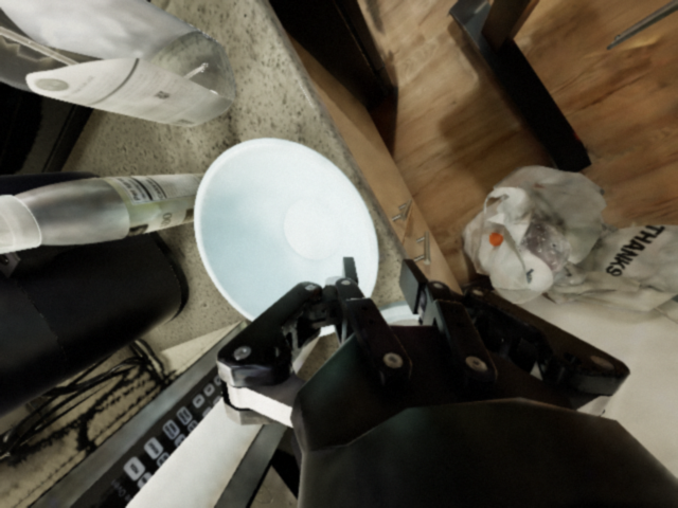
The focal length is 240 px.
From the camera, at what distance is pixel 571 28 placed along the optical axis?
0.742 meters

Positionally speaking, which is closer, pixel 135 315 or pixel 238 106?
pixel 238 106

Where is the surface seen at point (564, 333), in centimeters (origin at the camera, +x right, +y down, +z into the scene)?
(8.8, 3.1, 9.3)

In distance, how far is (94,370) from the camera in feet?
1.510

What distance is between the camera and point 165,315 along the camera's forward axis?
376 mm

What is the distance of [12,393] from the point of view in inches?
9.21

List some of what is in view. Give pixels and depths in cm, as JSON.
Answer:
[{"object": "plastic bag", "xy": [514, 233], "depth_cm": 66.6}]

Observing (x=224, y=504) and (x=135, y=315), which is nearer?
(x=224, y=504)

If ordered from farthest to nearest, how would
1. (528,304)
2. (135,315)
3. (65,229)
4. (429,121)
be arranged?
(429,121)
(528,304)
(135,315)
(65,229)

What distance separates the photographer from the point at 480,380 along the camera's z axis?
2.66 inches

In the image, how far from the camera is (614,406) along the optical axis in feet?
1.482

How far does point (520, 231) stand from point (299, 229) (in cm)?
66.9

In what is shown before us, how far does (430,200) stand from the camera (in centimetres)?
103.5

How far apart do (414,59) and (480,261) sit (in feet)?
2.550

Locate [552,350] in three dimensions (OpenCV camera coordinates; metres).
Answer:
(0.075, 0.034, 0.084)

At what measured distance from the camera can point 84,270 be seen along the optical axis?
0.284 m

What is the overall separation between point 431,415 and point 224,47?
34.6 centimetres

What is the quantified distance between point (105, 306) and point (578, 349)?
42.4cm
